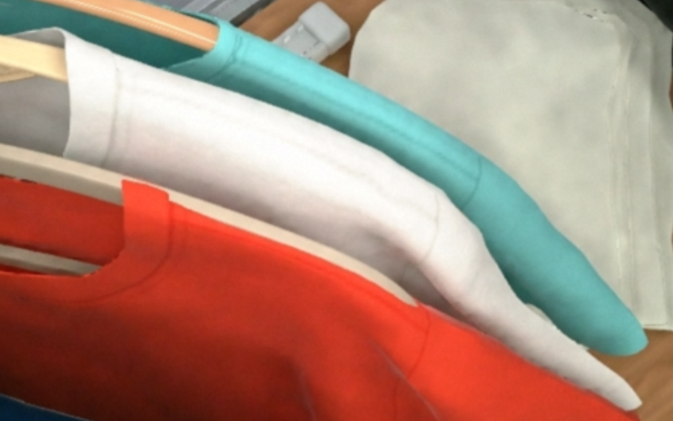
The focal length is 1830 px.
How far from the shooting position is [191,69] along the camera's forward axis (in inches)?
26.63

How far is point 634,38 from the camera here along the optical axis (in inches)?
43.92

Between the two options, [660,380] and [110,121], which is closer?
[110,121]

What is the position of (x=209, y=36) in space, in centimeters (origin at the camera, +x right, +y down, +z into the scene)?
(-4.6, -6.3, 66.8)

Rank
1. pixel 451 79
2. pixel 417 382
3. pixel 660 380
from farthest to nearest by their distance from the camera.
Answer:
pixel 451 79, pixel 660 380, pixel 417 382

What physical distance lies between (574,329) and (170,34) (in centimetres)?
25.4

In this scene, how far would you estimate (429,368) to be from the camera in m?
0.688

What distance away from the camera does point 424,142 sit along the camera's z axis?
0.698 meters

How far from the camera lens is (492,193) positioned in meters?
0.724

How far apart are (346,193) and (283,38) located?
20.16 inches

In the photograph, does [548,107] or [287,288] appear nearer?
[287,288]

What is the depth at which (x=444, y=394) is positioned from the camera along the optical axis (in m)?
0.698

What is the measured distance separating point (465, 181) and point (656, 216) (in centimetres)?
41.5

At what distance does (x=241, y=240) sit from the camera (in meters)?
0.652

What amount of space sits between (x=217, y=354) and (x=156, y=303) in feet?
0.138

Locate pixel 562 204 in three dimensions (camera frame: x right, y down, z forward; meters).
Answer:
(0.135, -0.004, 1.097)

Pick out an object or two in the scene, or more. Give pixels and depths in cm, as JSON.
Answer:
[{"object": "light yellow hanger", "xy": [8, 50], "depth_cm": 65.0}]

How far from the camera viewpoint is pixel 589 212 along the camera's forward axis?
109.2 centimetres
